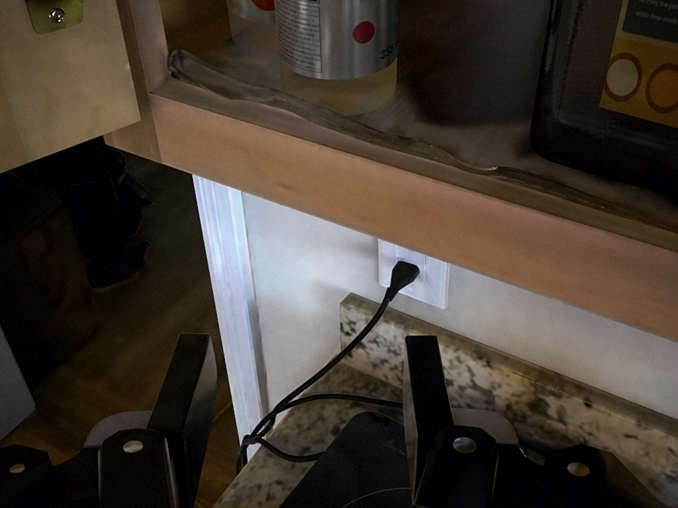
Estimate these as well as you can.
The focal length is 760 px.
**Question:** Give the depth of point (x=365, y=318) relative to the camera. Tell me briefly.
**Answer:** Measured from the camera, point (x=365, y=318) is 84.5 cm away.

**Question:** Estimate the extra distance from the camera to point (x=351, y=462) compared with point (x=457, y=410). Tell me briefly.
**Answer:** Point (x=351, y=462) sits deeper in the scene than point (x=457, y=410), by 58.6 cm.

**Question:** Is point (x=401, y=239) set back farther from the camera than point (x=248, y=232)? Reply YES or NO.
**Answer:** NO

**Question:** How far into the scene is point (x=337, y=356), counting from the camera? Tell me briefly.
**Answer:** From the lens, point (x=337, y=356) is about 81.2 cm away.

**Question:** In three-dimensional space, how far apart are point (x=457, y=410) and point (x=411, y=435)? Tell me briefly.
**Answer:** Between point (x=457, y=410) and point (x=411, y=435), the distance is 1.1 cm.

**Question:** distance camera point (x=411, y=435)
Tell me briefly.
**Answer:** The camera is separated from point (x=411, y=435) by 15.5 cm.

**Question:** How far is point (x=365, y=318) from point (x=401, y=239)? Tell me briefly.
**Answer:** Measured in 3D, the distance from point (x=365, y=318) to point (x=401, y=239) is 51.4 cm.

